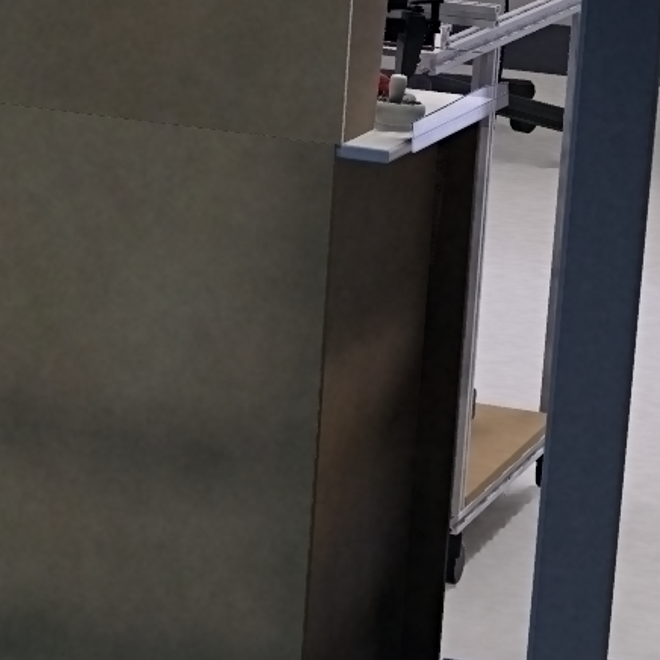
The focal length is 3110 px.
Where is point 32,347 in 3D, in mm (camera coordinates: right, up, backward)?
(-229, -13, -2394)

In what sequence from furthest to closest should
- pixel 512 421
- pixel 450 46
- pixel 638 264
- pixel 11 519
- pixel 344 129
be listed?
pixel 512 421 → pixel 450 46 → pixel 11 519 → pixel 344 129 → pixel 638 264

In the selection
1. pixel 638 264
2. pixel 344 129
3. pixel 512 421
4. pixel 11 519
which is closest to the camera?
pixel 638 264

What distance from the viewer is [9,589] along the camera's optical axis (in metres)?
2.444

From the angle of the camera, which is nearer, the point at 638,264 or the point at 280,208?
the point at 638,264

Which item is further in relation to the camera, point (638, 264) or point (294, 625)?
point (294, 625)

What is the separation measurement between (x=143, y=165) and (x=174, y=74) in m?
0.074

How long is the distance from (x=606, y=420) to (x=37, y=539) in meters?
0.898

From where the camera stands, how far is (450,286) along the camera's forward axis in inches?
100.89

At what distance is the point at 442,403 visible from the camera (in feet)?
8.483

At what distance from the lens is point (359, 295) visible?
2.388 meters

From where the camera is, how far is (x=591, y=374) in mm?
1616

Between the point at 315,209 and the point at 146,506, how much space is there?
27.6 cm

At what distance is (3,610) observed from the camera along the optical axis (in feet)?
8.035

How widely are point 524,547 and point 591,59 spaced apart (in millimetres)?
1587

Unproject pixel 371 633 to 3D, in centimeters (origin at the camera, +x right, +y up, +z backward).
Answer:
(3.4, -24.9, -255.0)

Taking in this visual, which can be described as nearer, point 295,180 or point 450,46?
point 295,180

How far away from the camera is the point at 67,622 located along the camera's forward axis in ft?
7.983

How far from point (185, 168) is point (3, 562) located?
35.7 centimetres

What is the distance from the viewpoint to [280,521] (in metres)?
2.357

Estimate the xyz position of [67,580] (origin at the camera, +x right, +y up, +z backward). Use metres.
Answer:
(-0.205, -0.196, -2.426)

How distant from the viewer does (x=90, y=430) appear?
239.3cm

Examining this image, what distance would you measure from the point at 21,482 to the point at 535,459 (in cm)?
92.7
